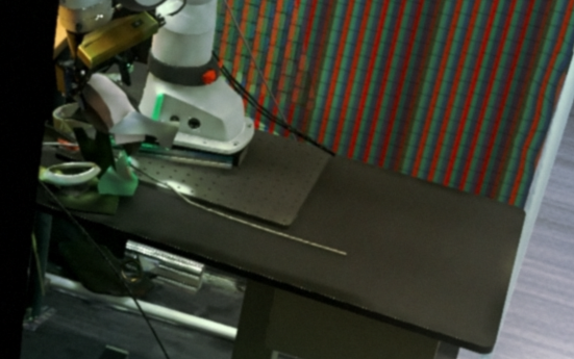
- At what distance from the camera does the curved white shell at pixel (x=106, y=112) appear?
- Approximately 2.54 m.
- Checking: how far is pixel (x=423, y=264) from my camera right now?
- I'd estimate 2.69 m.
- Give the 3D distance separating the curved white shell at pixel (x=106, y=112) and pixel (x=408, y=218).
- About 0.62 m apart.
